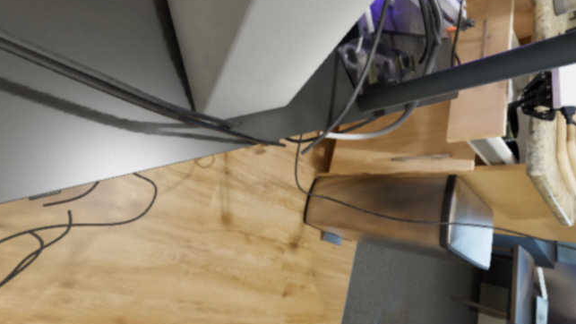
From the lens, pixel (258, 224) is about one hundred fourteen centimetres away.
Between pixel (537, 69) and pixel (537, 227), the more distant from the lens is pixel (537, 227).
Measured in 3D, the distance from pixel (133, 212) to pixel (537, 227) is one hundred seventy centimetres.
